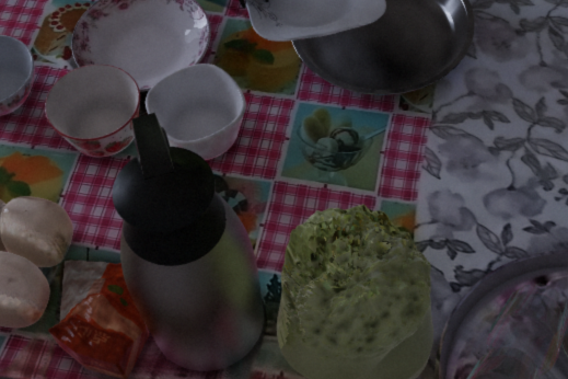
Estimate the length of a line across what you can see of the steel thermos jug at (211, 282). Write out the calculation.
Actual size ≈ 12.2 cm
Edges: (135, 306), (257, 268)
Apparent size = √((257 - 135)² + (306 - 268)²) = 128 px
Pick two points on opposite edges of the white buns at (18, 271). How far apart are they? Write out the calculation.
Actual size ≈ 14.7 cm
Edges: (18, 197), (18, 327)
Apparent size = 327 - 197 = 130 px
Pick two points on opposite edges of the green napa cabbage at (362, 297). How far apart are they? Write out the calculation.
Actual size ≈ 13.6 cm
Edges: (281, 297), (429, 297)
Apparent size = 429 - 281 = 148 px
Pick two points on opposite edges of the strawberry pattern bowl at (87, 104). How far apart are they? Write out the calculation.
Actual size ≈ 11.3 cm
Edges: (44, 110), (138, 110)
Apparent size = 138 - 44 = 94 px
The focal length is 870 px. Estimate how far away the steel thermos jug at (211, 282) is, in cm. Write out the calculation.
Depth = focal length · actual size / apparent size = 870 · 12.2 / 128 = 82.9 cm
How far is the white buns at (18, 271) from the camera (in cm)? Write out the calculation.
Depth = focal length · actual size / apparent size = 870 · 14.7 / 130 = 98.4 cm
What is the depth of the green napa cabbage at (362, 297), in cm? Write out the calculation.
Depth = focal length · actual size / apparent size = 870 · 13.6 / 148 = 79.9 cm
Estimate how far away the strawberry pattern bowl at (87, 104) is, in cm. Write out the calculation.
Depth = focal length · actual size / apparent size = 870 · 11.3 / 94 = 104.6 cm
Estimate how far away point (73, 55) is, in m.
1.113
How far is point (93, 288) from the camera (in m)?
0.965
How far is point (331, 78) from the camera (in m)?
1.077
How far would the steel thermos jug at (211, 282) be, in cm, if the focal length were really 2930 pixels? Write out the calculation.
Depth = focal length · actual size / apparent size = 2930 · 12.2 / 128 = 279.3 cm
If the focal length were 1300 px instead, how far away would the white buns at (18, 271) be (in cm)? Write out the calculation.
Depth = focal length · actual size / apparent size = 1300 · 14.7 / 130 = 147.0 cm
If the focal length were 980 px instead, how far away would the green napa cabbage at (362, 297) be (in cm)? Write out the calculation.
Depth = focal length · actual size / apparent size = 980 · 13.6 / 148 = 90.1 cm
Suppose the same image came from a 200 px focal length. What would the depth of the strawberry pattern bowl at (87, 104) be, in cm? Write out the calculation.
Depth = focal length · actual size / apparent size = 200 · 11.3 / 94 = 24.0 cm
